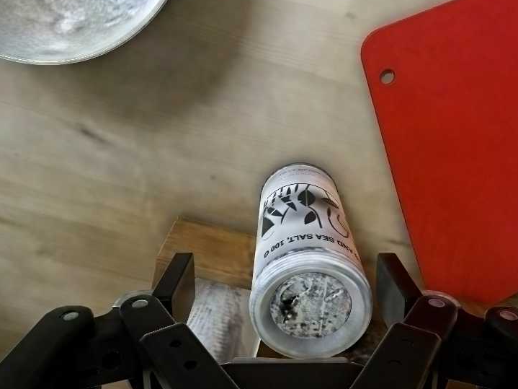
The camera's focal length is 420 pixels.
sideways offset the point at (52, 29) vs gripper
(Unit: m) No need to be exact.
left by 0.11 m
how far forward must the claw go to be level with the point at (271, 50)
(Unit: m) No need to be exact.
approximately 0.08 m
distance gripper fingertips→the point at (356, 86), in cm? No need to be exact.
approximately 12 cm
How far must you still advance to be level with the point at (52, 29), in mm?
approximately 51 mm
